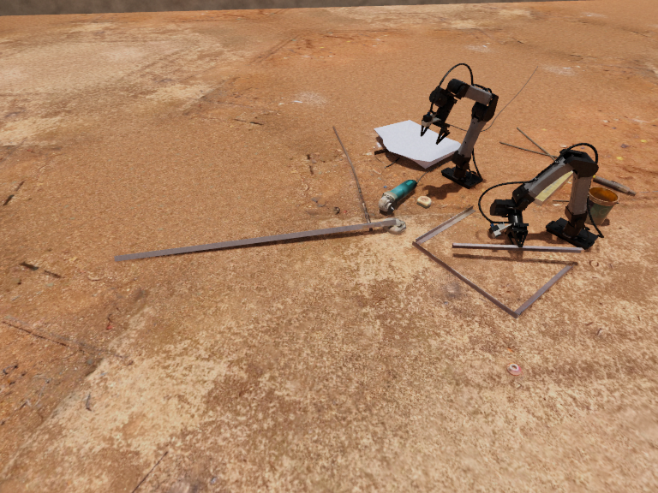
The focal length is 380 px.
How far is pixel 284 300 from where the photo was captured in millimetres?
1490

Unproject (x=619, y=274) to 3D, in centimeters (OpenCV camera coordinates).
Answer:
(121.5, 11.7, 160.5)

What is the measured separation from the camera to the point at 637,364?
1294 millimetres

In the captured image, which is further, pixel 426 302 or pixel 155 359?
pixel 426 302

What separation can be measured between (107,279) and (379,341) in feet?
3.694

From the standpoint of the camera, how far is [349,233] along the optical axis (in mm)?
1793

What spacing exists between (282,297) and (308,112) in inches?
68.95

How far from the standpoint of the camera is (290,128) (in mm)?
2599

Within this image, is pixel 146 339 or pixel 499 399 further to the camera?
pixel 146 339

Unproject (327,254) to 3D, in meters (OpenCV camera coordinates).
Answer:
(-0.006, 0.036, 1.684)

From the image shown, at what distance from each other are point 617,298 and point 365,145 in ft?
5.076

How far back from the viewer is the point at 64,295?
1504mm

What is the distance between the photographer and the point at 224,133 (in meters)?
2.538

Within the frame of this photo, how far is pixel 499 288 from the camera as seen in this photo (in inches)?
60.69

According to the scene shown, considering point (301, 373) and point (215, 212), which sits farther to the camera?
point (215, 212)

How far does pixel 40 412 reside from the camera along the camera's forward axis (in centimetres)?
116.4

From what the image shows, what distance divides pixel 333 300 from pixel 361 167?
1.015 m
